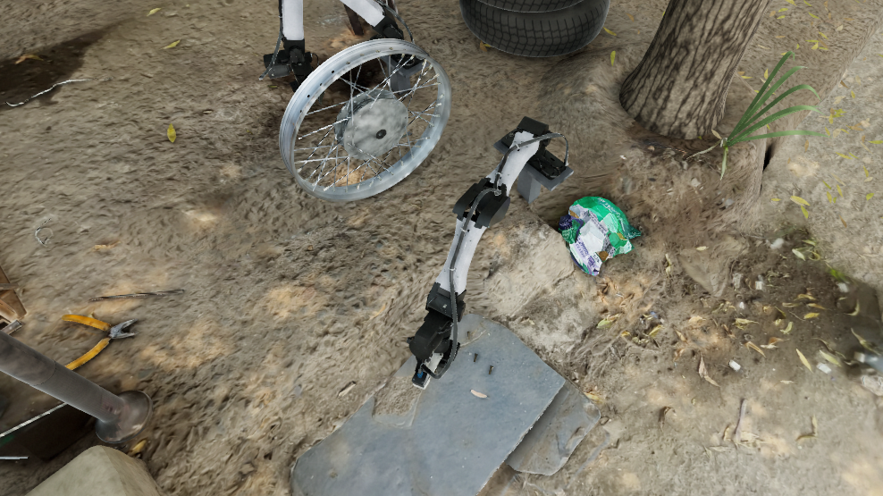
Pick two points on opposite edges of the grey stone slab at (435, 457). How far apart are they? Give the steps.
True size ≈ 35.0 cm
Endpoints: (367, 401), (478, 492)
Size in pixels = √((478 − 367)² + (492 − 401)²) = 144 px
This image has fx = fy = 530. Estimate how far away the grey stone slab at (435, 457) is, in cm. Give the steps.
Distance = focal length × true size / size in pixels = 530 × 35.0 / 144 = 128.8 cm
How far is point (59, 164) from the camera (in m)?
1.575
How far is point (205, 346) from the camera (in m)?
1.277
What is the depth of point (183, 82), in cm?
183.1
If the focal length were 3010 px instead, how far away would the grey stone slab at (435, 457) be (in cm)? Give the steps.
Distance = focal length × true size / size in pixels = 3010 × 35.0 / 144 = 731.6 cm
